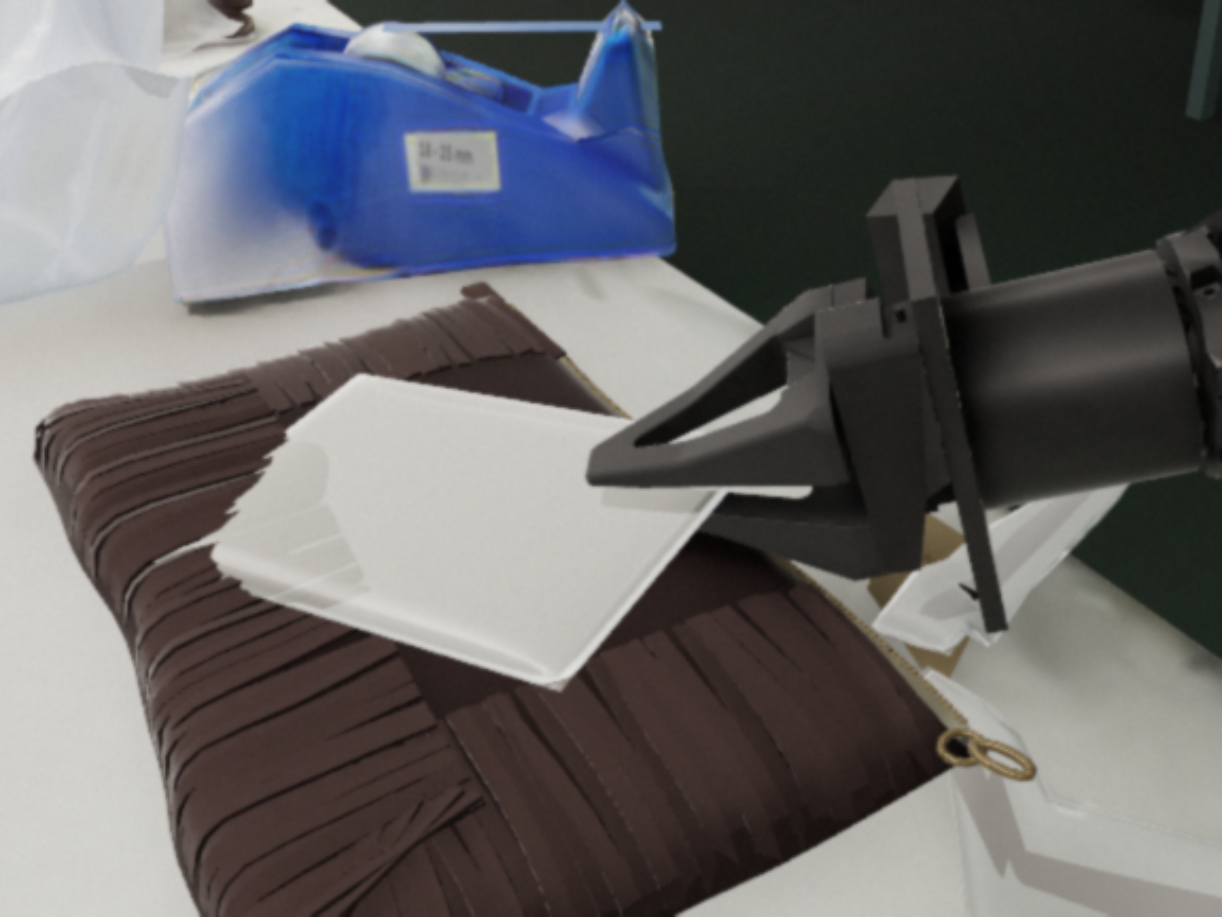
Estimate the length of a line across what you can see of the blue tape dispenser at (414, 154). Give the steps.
Actual span ≈ 10.9 cm
Endpoints: (401, 23), (426, 275)
Span in the image = √((426 - 401)² + (275 - 23)²) = 253 px
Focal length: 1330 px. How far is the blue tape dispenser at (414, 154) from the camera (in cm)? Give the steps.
Depth = focal length · actual span / span in the image = 1330 · 10.9 / 253 = 57.3 cm
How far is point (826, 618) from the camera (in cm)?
34.4
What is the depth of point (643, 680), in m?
0.327
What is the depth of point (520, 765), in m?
0.311
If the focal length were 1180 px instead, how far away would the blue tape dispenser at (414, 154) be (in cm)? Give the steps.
Depth = focal length · actual span / span in the image = 1180 · 10.9 / 253 = 50.8 cm
